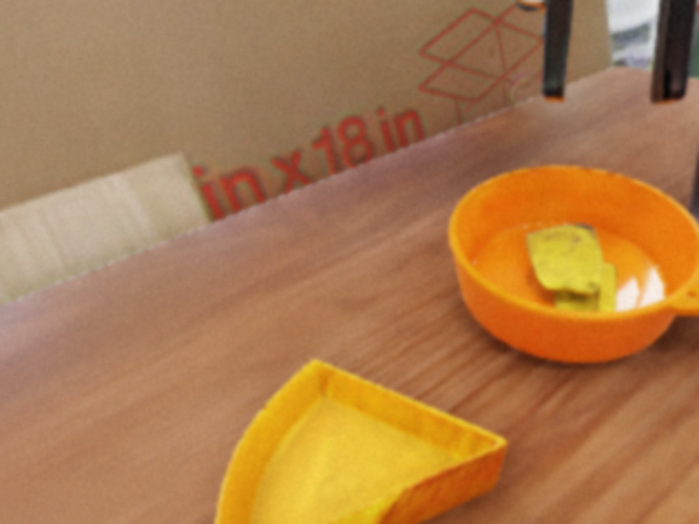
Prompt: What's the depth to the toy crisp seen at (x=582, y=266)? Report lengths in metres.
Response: 0.174 m.

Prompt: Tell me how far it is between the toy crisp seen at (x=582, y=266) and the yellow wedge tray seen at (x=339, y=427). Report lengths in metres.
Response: 0.097 m.

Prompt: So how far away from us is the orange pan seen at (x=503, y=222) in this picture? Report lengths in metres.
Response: 0.216 m.

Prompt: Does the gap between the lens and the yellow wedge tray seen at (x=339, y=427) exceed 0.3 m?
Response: No.

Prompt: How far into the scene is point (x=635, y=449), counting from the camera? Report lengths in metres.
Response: 0.133 m.

